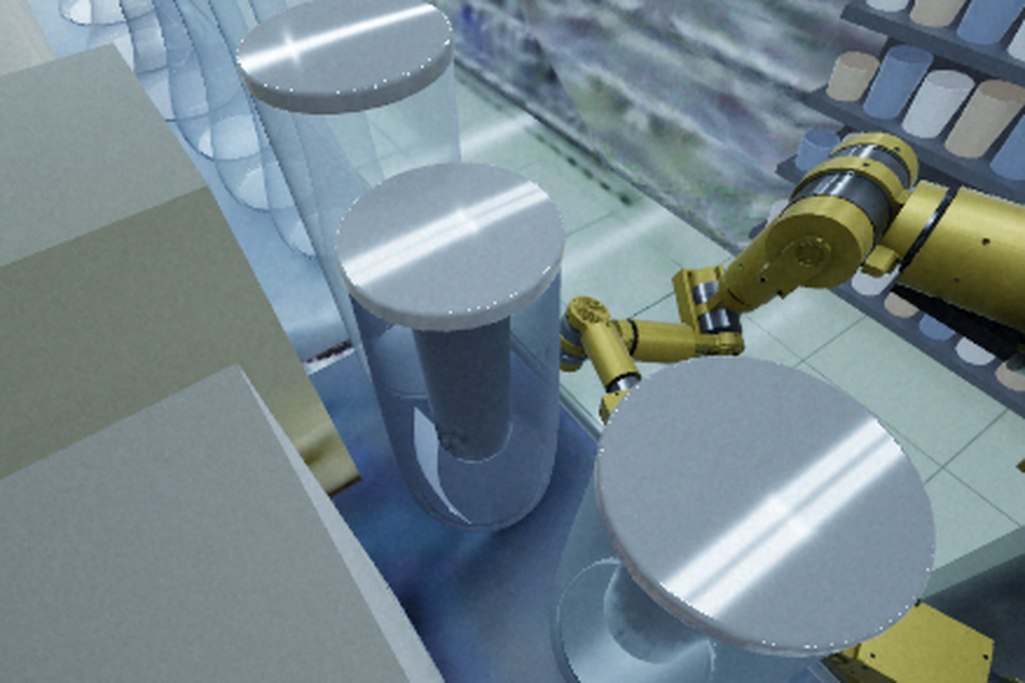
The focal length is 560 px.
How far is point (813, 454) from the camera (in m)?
0.160
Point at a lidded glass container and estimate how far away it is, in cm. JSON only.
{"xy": [750, 588], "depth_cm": 14.0}
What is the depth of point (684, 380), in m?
0.177
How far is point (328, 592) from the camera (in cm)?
11.5
